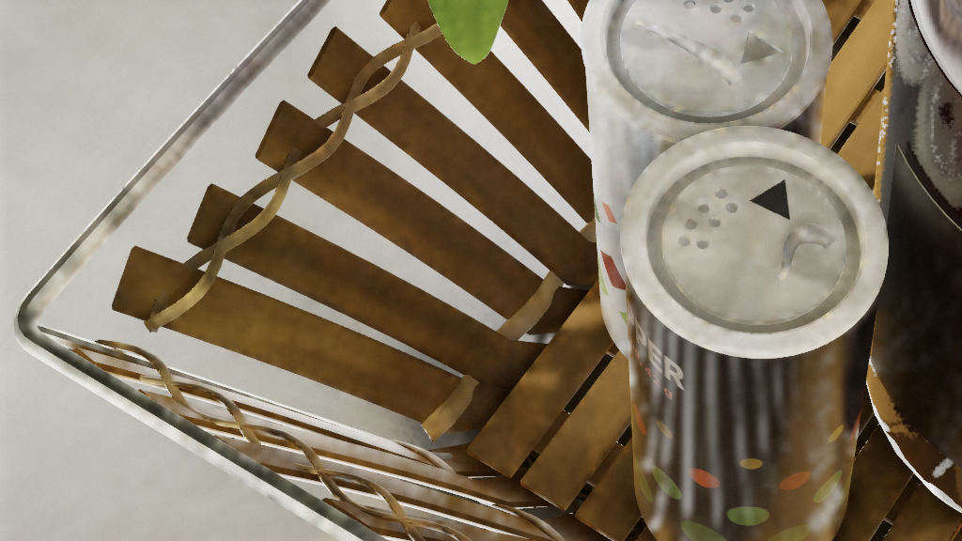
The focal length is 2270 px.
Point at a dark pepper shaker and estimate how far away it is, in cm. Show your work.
Location: (781, 403)
Endpoints: (627, 333), (873, 333)
Size in the image = 873 - 627 = 246 px
Actual size ≈ 3.9 cm
Depth = focal length * actual size / size in the image = 2270 * 3.9 / 246 = 36.0 cm
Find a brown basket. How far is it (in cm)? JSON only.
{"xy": [535, 418], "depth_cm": 44.5}
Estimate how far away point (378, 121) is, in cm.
40.7
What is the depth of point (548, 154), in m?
0.449
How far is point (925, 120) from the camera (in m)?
0.333
